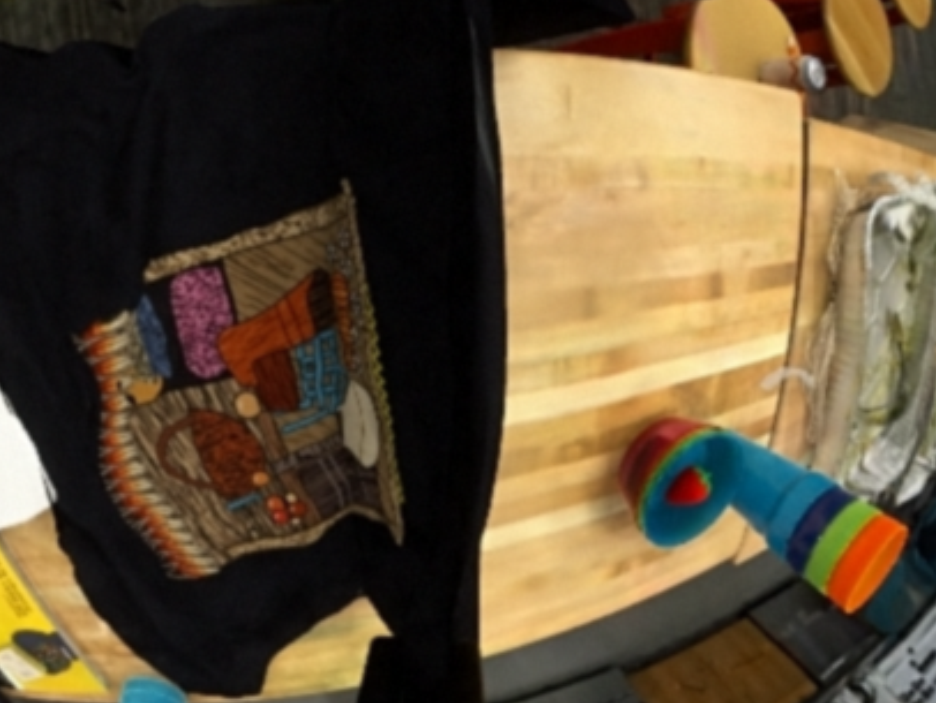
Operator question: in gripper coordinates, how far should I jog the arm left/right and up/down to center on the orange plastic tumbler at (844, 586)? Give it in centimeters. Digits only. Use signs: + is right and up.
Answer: 31.8, -16.0
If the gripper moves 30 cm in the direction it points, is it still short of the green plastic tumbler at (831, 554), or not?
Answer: No.
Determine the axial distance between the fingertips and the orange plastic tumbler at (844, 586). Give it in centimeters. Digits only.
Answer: 19.5
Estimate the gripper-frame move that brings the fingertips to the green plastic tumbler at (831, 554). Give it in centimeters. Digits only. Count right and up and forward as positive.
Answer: 31.3, -13.9, 21.8
